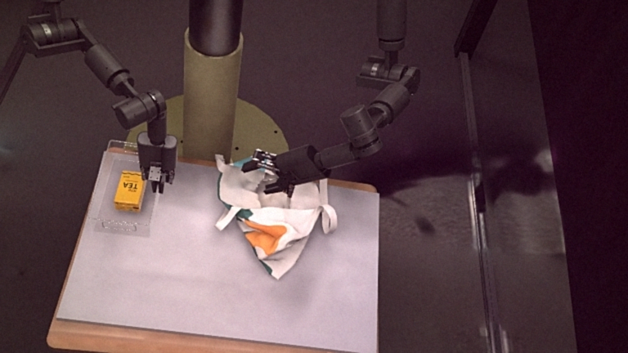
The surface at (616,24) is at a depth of 278 cm.
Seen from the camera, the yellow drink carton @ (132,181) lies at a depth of 193 cm.
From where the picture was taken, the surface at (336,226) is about 193 cm away.
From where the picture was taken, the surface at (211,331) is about 177 cm away.
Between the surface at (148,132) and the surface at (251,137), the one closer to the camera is the surface at (148,132).
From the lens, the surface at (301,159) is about 163 cm away.
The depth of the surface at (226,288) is 185 cm.
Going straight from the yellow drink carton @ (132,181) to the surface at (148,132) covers 27 cm.
